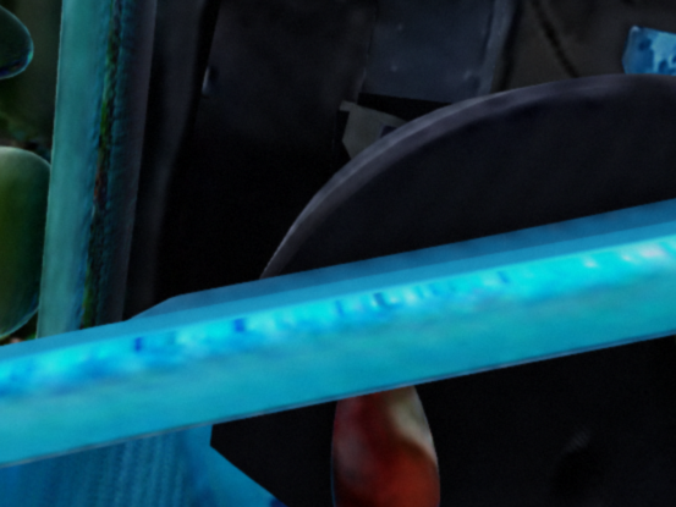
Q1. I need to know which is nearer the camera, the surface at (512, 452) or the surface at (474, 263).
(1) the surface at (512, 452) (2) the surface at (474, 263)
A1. 2

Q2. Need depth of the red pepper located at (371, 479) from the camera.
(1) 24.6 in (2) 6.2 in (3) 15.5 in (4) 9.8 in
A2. 2

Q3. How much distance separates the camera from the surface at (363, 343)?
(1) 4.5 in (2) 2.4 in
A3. 2

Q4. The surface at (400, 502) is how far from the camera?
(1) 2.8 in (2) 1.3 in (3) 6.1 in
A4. 3

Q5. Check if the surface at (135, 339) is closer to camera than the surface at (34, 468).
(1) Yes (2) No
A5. 1

